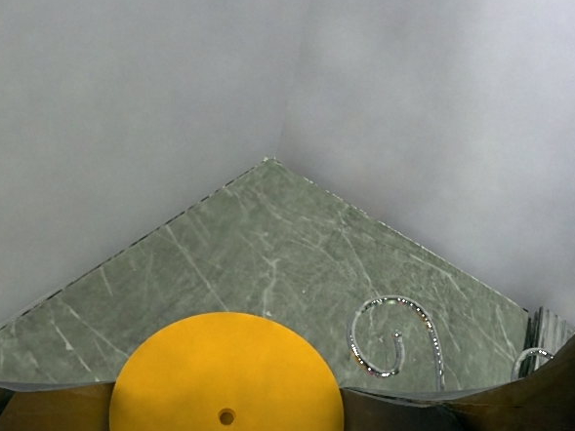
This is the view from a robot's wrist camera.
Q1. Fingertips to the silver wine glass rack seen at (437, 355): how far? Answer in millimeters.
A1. approx 123 millimeters

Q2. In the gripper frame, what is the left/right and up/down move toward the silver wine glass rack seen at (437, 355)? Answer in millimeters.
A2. right 109 millimeters; down 36 millimeters

